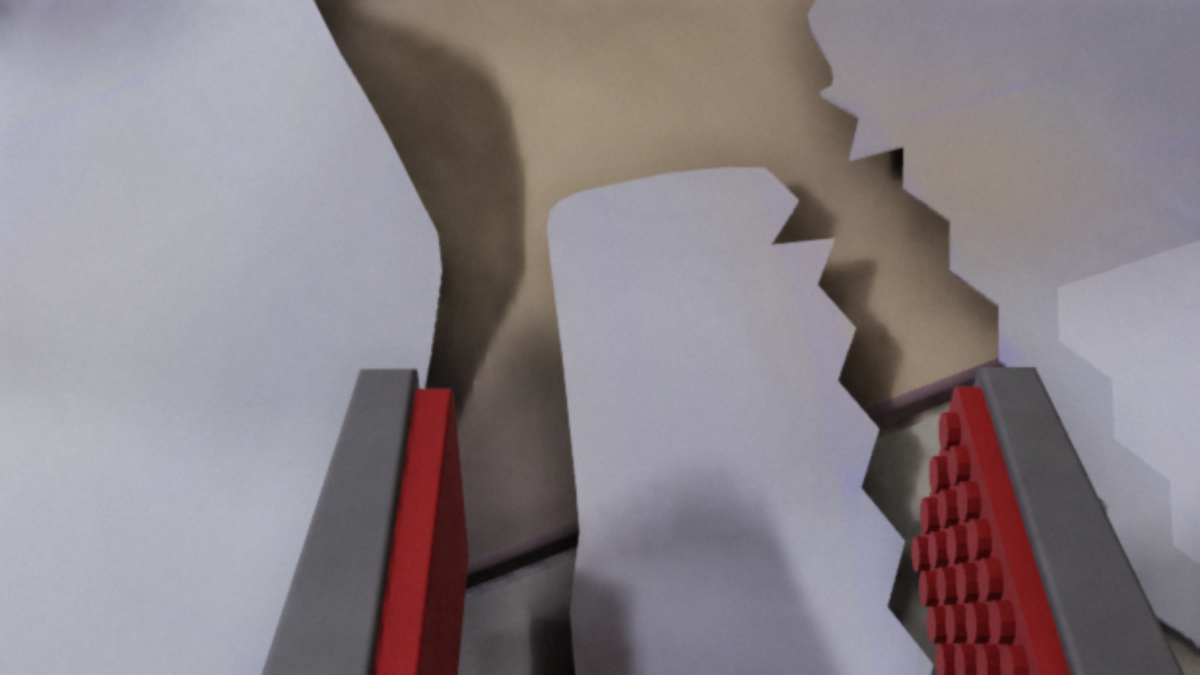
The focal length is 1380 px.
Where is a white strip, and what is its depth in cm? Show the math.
Position in the image: (678, 514)
Opposite edges: (570, 436), (870, 418)
Size in the image = √((870 - 570)² + (436 - 418)²) = 301 px
Physical size ≈ 3.2 cm
Distance from the camera = focal length · physical size / size in the image = 1380 · 3.2 / 301 = 14.7 cm
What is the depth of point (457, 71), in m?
0.194
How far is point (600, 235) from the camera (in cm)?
16.2
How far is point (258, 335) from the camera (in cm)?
15.3
